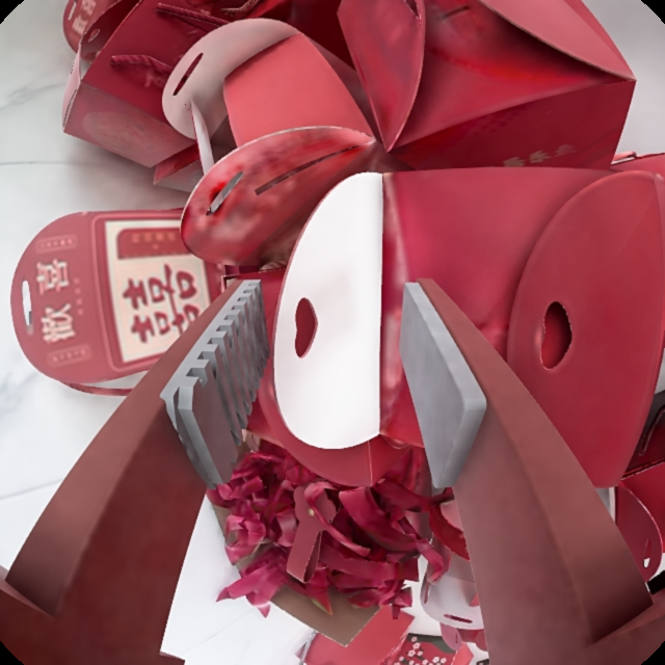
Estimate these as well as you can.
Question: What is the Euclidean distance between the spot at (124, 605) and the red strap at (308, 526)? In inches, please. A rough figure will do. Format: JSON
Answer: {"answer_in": 8}

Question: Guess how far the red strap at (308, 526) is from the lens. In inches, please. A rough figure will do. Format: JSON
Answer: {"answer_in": 8}

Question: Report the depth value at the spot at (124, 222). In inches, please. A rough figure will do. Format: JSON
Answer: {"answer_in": 5}

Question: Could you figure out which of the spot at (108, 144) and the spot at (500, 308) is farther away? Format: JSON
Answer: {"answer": "spot at (108, 144)"}

